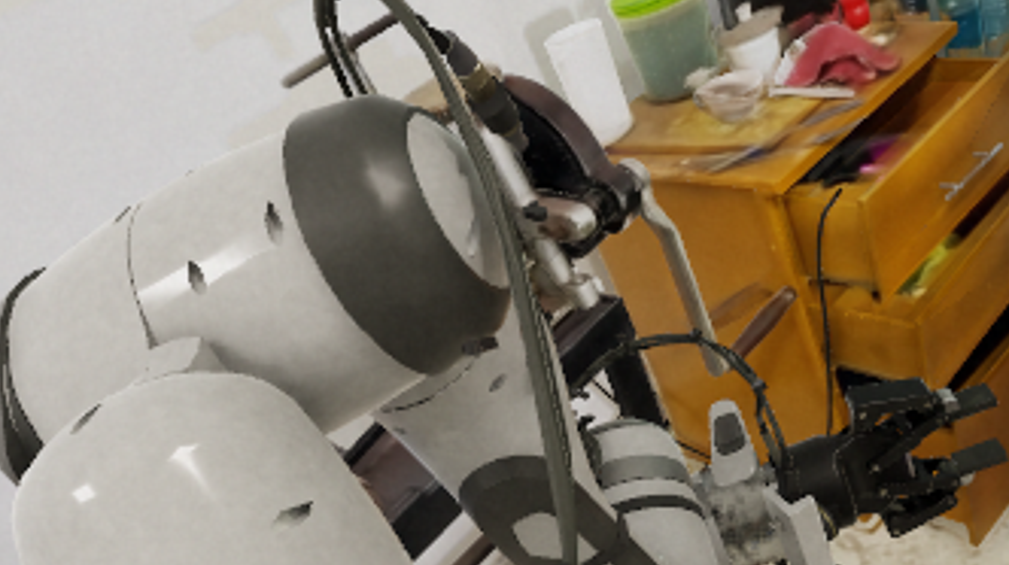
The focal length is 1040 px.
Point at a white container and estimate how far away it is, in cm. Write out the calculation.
Position in the image: (566, 53)
Edges: (570, 24), (608, 139)
Apparent size = sqrt((608 - 570)^2 + (139 - 24)^2) = 121 px
Physical size: about 20.8 cm
Depth = focal length * physical size / apparent size = 1040 * 20.8 / 121 = 178.8 cm
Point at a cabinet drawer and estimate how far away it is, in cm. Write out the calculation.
Position in the image: (961, 162)
Edges: (884, 127), (963, 216)
Apparent size = sqrt((963 - 884)^2 + (216 - 127)^2) = 119 px
Physical size: about 19.1 cm
Depth = focal length * physical size / apparent size = 1040 * 19.1 / 119 = 166.9 cm
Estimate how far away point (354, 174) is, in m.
0.331
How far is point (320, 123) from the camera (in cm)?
34.5
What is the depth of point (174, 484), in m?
0.284
